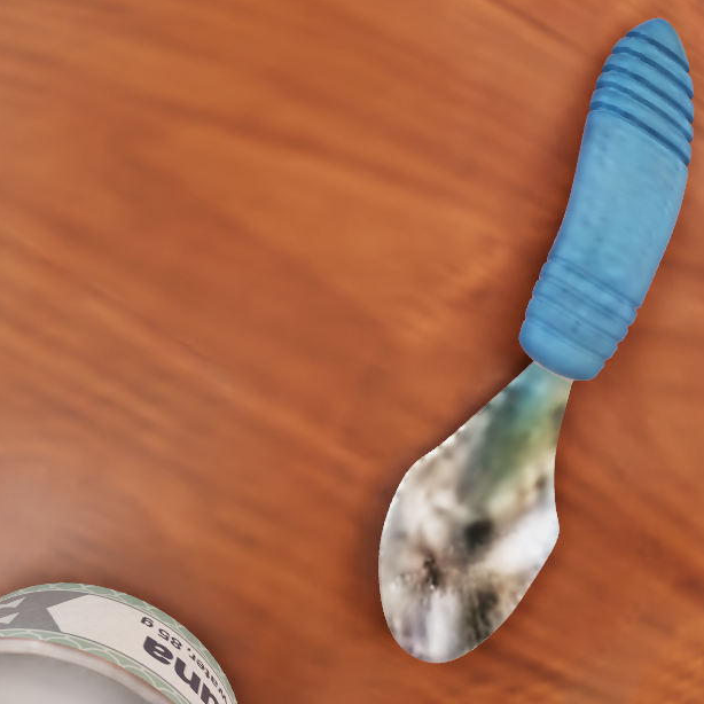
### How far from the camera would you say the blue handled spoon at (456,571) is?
119 mm

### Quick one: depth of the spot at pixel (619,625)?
128 mm

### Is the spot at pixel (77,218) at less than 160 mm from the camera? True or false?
true

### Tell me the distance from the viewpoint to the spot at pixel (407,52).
123 mm

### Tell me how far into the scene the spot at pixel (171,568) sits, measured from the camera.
116 mm

